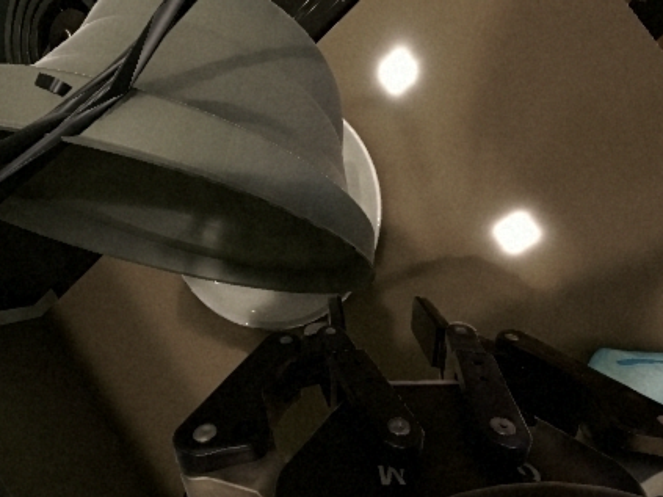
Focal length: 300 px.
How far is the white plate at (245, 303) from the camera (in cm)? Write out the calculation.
True span ≈ 3.7 cm
Edge pixels: (261, 329), (265, 290)
Apparent span = sqrt((265 - 261)^2 + (329 - 290)^2) = 39 px
Distance from the camera = focal length * true span / apparent span = 300 * 3.7 / 39 = 28.5 cm
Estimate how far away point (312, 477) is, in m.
0.068
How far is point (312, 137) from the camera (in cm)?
13.6
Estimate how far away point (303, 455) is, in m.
0.073
